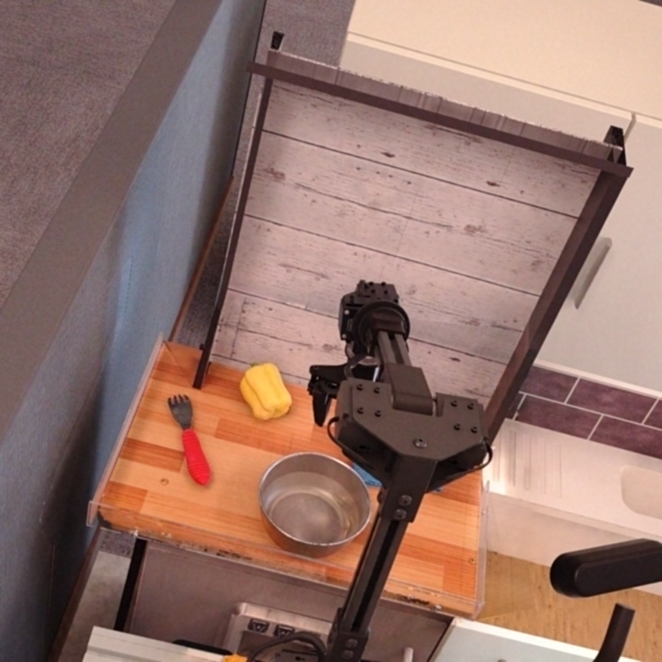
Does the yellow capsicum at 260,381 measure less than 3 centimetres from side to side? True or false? False.
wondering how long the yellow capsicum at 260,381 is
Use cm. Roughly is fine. 7
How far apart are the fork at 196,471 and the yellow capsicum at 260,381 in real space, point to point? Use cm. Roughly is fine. 14
